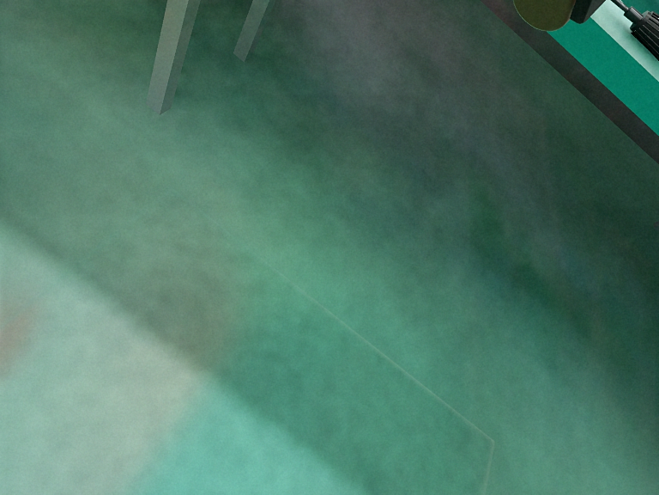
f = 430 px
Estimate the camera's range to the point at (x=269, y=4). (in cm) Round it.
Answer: 111 cm
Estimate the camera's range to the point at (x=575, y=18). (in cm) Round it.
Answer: 10 cm
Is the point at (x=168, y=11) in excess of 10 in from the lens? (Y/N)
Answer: Y
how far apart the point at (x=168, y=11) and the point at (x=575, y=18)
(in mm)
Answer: 898 mm
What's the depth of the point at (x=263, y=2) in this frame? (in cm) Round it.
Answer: 111 cm
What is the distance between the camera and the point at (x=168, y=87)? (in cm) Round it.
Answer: 95 cm
